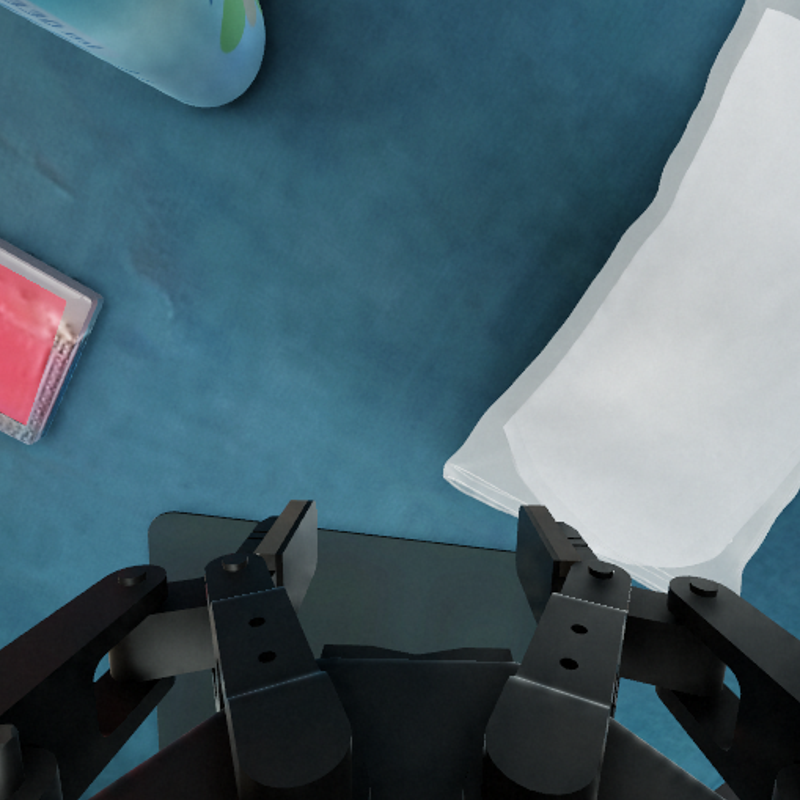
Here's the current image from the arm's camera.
To center the white plastic package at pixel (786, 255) on the tool axis, the gripper moves 14.0 cm to the right and 8.5 cm up.
To line up with the spot at pixel (642, 168), the gripper must shift right.
In the gripper's camera frame, the direction toward the spot at pixel (426, 7) is up.
Taken left-right from the claw, the spot at pixel (426, 7) is located 0.4 cm to the right.
The TCP, moving up or down in the tool frame to center on the spot at pixel (642, 168), needs to go 12.8 cm up.
Looking down the gripper's axis, the fingertips are behind the white plastic package by 6.5 cm.
The forward offset of the spot at pixel (426, 7) from the gripper's fingertips along the approach axis is 10.7 cm.
